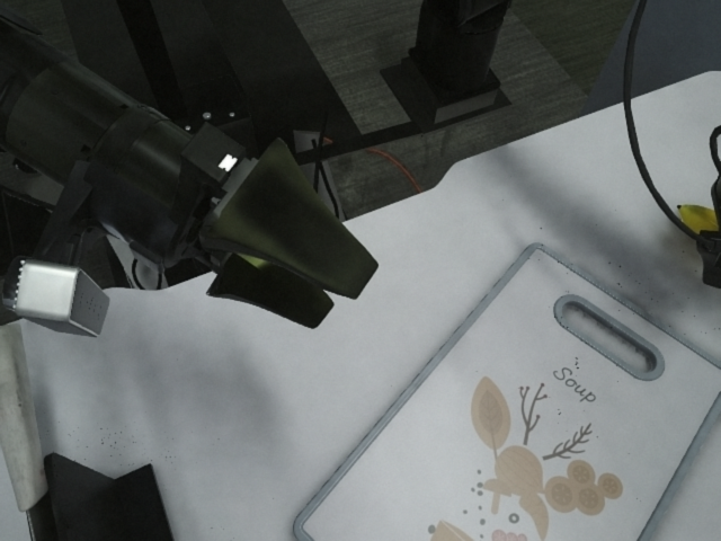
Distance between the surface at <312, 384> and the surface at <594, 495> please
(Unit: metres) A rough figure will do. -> 0.25 meters
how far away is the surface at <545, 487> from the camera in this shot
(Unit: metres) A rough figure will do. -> 0.46 meters
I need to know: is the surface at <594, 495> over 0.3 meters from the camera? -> yes
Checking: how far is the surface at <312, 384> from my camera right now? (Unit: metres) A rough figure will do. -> 0.51 meters
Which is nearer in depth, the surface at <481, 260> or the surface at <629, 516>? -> the surface at <629, 516>
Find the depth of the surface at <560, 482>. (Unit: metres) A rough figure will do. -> 0.46 meters
